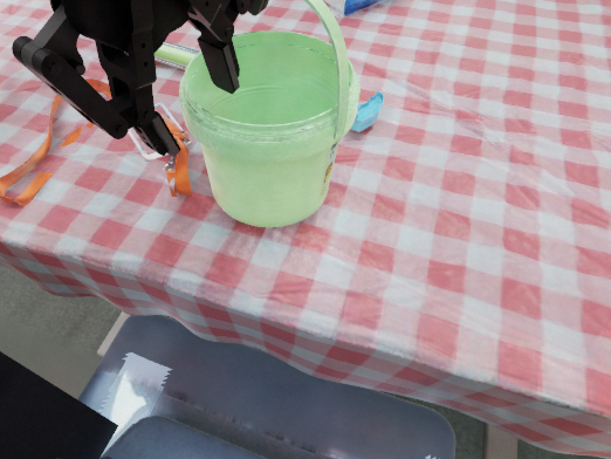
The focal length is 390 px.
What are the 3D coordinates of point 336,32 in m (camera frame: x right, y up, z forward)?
(0.017, 0.126, 0.266)

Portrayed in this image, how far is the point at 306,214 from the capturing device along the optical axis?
381 mm

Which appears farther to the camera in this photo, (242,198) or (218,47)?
(242,198)

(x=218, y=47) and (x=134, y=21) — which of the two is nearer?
(x=134, y=21)

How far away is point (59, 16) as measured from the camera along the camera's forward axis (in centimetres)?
16.8

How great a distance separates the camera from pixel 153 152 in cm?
43.0

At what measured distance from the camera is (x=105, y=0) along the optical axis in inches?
6.80

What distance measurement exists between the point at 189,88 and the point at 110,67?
0.117 m

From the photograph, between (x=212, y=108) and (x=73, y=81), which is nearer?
(x=73, y=81)

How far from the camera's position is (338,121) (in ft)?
0.969

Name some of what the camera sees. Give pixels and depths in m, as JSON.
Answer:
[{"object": "orange lanyard", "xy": [1, 185], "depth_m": 0.378}, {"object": "light green bucket", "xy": [282, 111], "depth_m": 0.422}]

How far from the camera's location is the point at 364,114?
18.54 inches

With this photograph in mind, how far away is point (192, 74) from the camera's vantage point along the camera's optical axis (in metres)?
0.332

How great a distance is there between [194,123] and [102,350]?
3.025ft

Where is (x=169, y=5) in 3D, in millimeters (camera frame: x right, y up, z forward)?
(-72, 115, 202)

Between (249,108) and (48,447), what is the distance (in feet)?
1.476

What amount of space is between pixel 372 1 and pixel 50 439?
76.3 centimetres

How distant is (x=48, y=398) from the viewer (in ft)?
1.239
